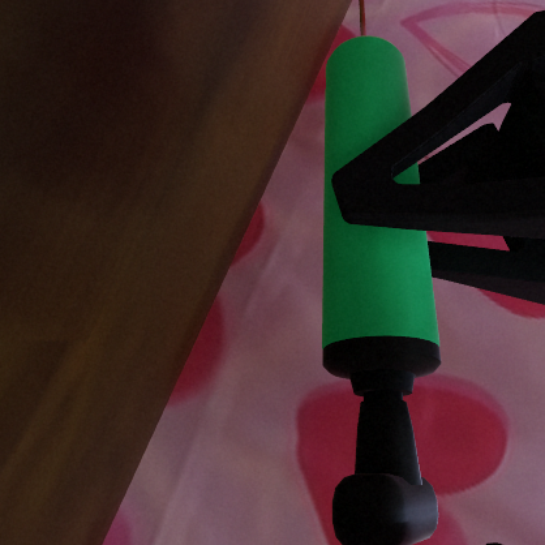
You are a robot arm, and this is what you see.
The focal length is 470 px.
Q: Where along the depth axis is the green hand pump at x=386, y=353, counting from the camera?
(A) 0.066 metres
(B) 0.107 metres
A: B
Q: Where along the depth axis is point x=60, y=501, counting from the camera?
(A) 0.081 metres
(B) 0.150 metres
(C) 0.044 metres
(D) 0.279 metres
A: D
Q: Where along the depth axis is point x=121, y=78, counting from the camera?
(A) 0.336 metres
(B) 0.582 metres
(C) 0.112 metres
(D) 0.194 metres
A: D
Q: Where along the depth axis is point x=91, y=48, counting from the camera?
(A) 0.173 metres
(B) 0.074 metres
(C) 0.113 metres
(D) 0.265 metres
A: A
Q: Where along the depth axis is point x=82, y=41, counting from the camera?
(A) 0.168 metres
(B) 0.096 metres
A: A
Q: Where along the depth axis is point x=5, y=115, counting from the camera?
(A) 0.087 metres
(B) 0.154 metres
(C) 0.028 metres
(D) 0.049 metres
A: B
